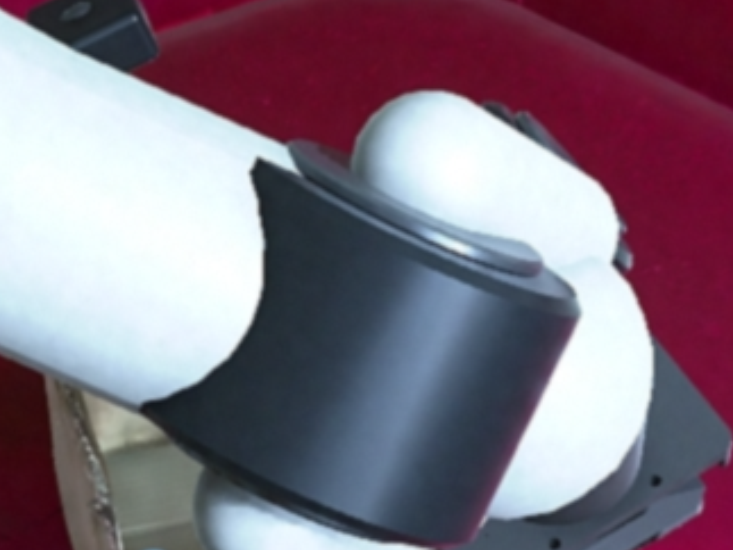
[request] Which is the more distant of the spot at pixel (681, 419) and the spot at pixel (71, 114)?
[reply] The spot at pixel (681, 419)
[request] Using depth, how far is the spot at pixel (268, 273) from the spot at pixel (71, 114)?
[reply] 2 inches
[request] At what distance from the camera does the spot at pixel (71, 489) appear?
[reply] 65 inches
[request] From where this photo was taken, how far away is the spot at pixel (479, 173)?
[reply] 37 inches
[request] What's the depth to the spot at pixel (482, 162)?
[reply] 37 inches
